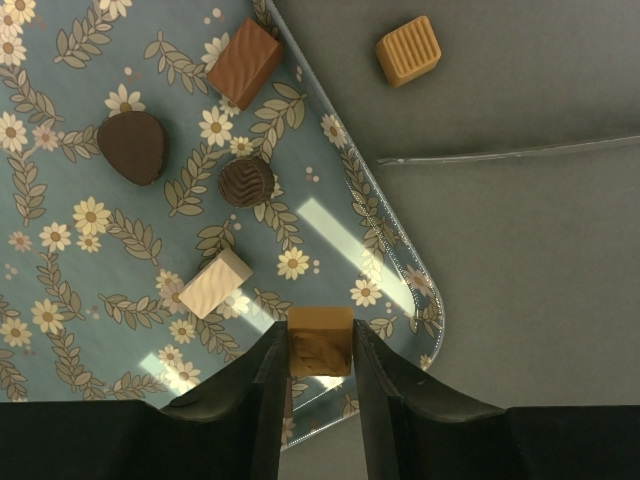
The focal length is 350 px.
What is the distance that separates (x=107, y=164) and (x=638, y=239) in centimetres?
29.3

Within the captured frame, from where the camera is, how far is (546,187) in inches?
7.55

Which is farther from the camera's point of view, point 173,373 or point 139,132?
point 173,373

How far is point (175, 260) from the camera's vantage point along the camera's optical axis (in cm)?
19.8

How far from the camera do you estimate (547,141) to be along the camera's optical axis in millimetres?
186

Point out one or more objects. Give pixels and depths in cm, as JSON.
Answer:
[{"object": "golden brown chocolate", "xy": [401, 56], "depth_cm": 16.4}, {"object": "dark brown round chocolate", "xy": [233, 181], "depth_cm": 17.0}, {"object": "orange chocolate", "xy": [329, 334], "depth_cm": 13.5}, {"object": "brown rectangular chocolate", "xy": [242, 55], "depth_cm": 16.0}, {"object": "white rectangular chocolate", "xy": [211, 277], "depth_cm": 18.5}]

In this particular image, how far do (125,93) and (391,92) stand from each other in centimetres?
13.5

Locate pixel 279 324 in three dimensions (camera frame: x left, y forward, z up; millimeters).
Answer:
(16, 139, -33)

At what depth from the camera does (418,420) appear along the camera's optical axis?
2.45 inches

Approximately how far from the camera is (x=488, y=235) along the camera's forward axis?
19.8cm

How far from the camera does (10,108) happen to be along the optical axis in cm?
18.2

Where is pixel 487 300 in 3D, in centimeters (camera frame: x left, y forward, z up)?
(-9.8, 20.7, -3.5)

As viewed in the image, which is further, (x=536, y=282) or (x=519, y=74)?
(x=536, y=282)

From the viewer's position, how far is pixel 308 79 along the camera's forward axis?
165mm

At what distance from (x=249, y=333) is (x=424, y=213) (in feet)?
0.40

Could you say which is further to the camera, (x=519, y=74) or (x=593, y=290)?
(x=593, y=290)

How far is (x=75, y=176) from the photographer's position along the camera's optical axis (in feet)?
0.62

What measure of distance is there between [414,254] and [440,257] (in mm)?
29
